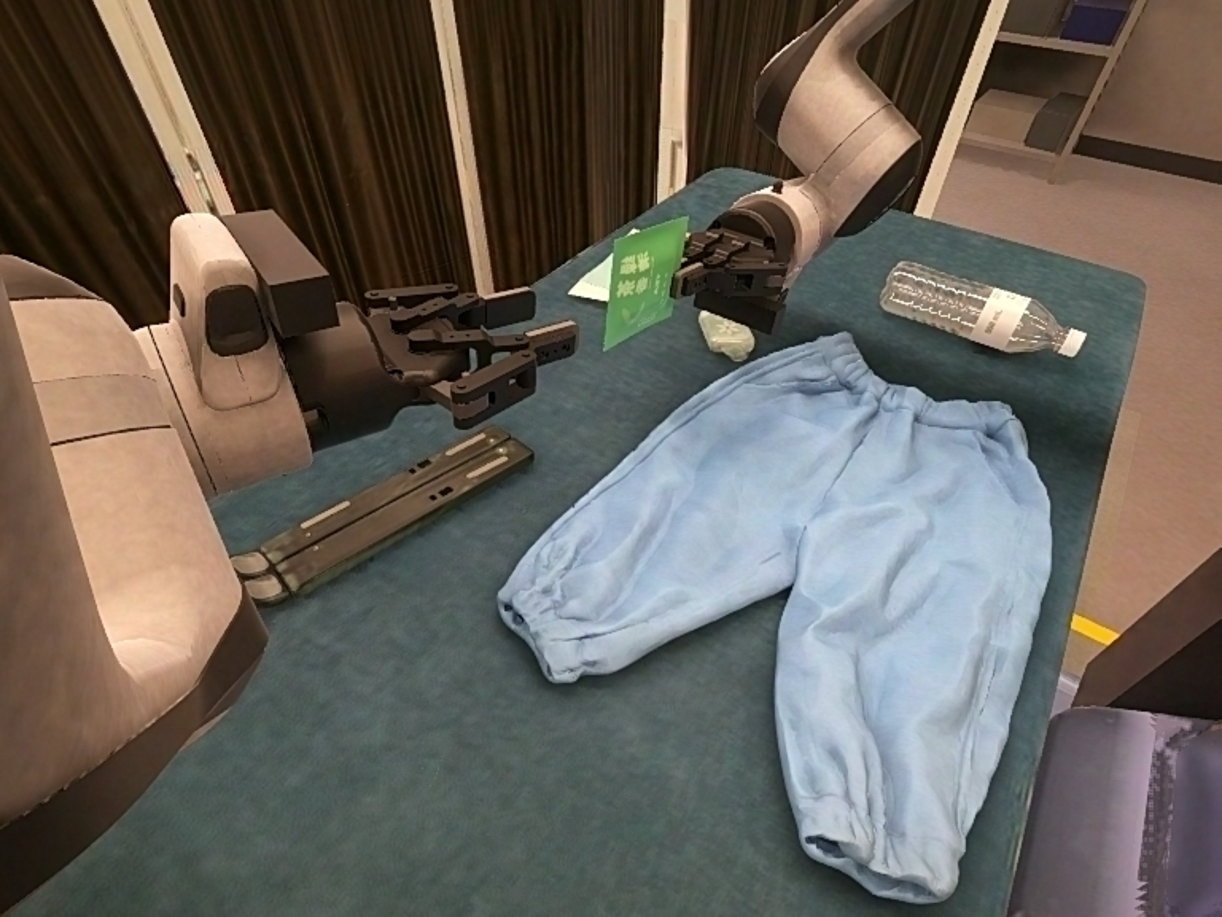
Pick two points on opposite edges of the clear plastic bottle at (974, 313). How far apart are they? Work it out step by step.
Actual span ≈ 6.2 cm
Edges: (967, 337), (984, 285)
Apparent span = √((984 - 967)² + (337 - 285)²) = 55 px
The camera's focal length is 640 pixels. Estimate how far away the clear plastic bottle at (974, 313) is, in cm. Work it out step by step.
Depth = focal length · actual span / apparent span = 640 · 6.2 / 55 = 72.1 cm
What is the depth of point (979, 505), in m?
0.574
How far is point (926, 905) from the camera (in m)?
0.386
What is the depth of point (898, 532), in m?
0.545
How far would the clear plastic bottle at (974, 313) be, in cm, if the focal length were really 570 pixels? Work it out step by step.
Depth = focal length · actual span / apparent span = 570 · 6.2 / 55 = 64.3 cm
